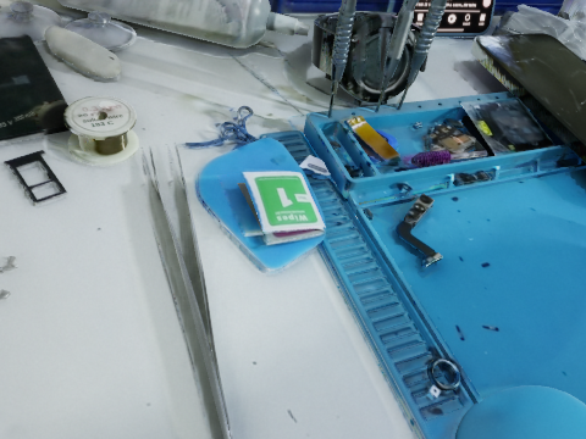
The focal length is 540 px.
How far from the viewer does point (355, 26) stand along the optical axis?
31.0 cm

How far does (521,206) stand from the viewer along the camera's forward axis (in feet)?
0.957

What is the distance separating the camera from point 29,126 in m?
0.273

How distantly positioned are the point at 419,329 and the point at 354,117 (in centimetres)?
13.1

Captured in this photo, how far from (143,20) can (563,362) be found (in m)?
0.305

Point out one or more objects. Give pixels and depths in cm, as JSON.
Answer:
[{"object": "blue scraper card", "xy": [276, 156], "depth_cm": 28.3}, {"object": "black phone battery", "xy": [11, 101], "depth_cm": 28.3}, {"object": "green wipes packet", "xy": [276, 211], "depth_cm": 24.4}]

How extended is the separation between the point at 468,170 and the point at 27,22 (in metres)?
0.277

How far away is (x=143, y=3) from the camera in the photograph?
0.335 metres

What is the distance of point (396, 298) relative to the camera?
237 mm

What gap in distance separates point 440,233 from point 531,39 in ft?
0.696

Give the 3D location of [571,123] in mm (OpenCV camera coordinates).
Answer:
(168, -58, 322)

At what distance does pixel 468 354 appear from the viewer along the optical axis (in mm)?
221

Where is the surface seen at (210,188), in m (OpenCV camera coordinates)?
(-0.040, -0.015, 0.265)

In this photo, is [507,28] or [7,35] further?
[507,28]

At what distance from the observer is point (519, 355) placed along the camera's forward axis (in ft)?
0.738

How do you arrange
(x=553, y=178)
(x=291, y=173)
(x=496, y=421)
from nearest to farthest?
(x=496, y=421) < (x=291, y=173) < (x=553, y=178)

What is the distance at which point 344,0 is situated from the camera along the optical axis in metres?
0.255

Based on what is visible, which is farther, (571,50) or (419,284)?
(571,50)
